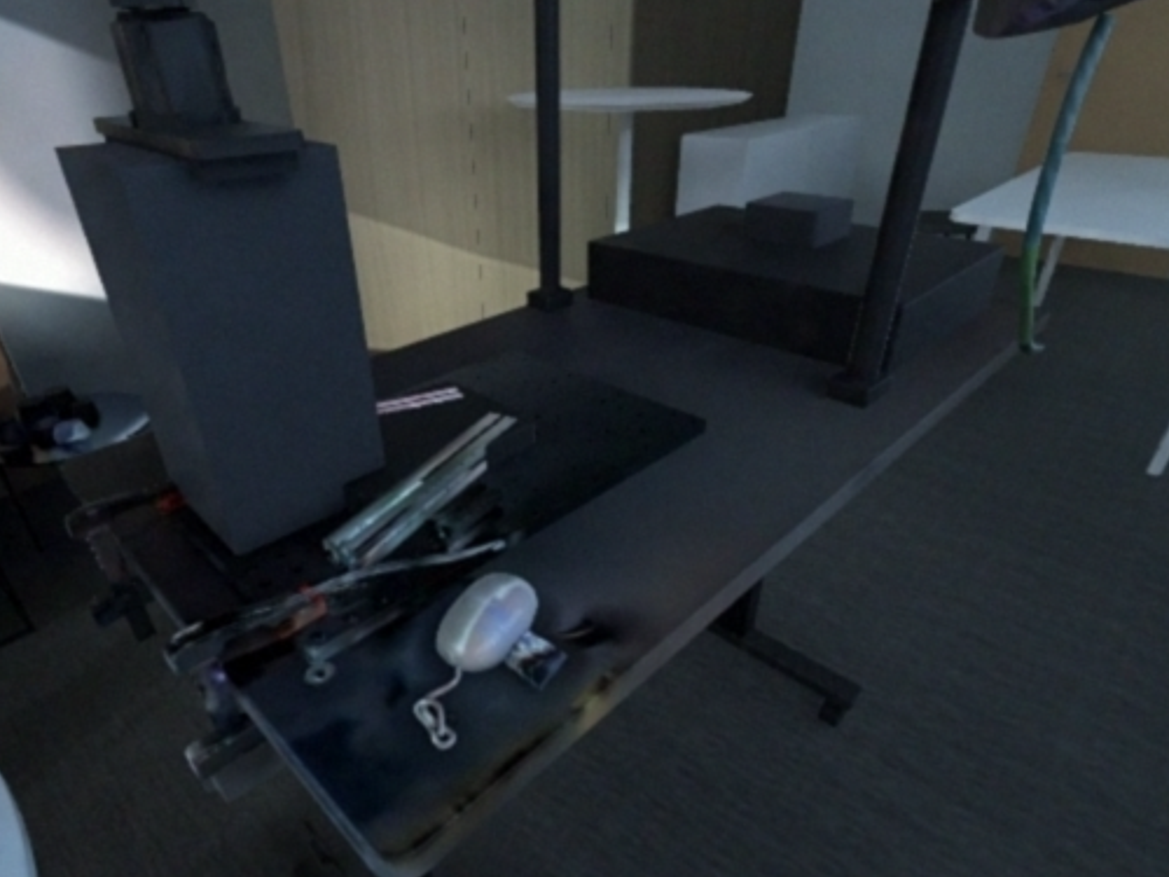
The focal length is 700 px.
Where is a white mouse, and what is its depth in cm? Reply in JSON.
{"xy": [492, 604], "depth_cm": 47.6}
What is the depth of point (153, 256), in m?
0.433
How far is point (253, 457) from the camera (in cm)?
53.1
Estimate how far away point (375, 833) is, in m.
0.372
